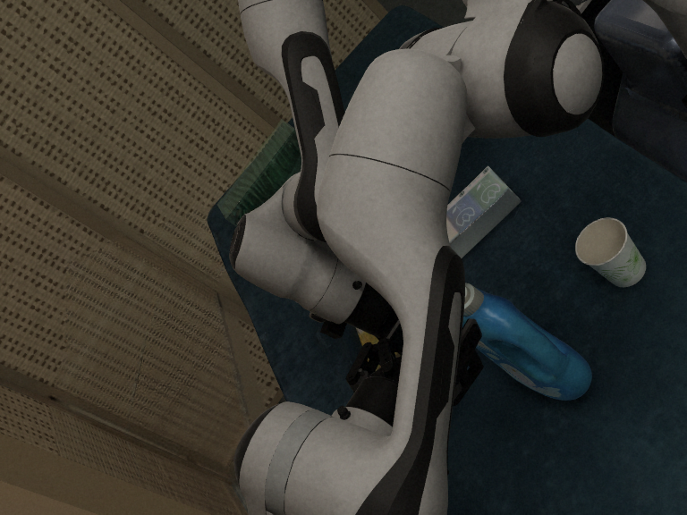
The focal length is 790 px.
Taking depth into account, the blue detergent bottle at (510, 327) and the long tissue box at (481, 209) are 39 cm apart.
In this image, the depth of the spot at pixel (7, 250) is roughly 200 cm.
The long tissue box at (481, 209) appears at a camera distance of 127 cm.
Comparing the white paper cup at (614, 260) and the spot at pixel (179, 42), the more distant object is the spot at pixel (179, 42).
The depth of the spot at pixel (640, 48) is 126 cm.
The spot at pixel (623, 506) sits 93 cm from the camera.
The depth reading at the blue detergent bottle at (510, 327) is 91 cm.
